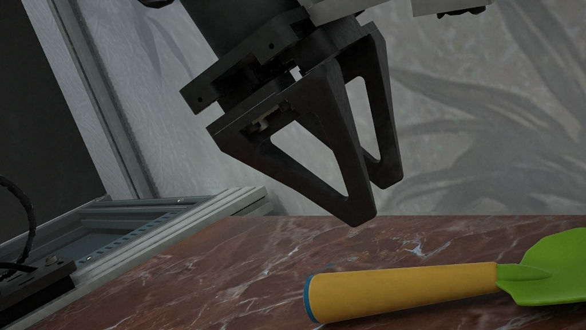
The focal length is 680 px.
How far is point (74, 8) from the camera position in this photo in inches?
37.31

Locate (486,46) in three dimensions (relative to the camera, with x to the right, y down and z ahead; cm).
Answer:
(13.7, -8.4, 47.8)

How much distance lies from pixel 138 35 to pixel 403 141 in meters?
0.419

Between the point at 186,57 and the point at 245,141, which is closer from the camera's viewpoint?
the point at 245,141

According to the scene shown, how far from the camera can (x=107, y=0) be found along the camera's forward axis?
870 millimetres

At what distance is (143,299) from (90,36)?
0.524 metres

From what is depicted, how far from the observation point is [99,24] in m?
0.914

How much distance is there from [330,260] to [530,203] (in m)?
0.160

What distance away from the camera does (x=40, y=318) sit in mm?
604

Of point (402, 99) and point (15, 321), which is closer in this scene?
point (402, 99)

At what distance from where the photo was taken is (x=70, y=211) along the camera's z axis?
111.7 centimetres

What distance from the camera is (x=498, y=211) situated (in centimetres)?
53.1

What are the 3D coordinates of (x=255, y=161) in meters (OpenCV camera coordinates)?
(-0.018, -0.001, 0.317)

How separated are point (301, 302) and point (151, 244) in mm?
309

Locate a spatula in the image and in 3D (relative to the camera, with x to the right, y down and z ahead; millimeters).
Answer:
(546,271), at (124, 52, 330)

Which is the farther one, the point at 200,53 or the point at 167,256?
the point at 200,53

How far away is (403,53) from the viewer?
0.538 m

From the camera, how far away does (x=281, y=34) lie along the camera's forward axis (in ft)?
0.920
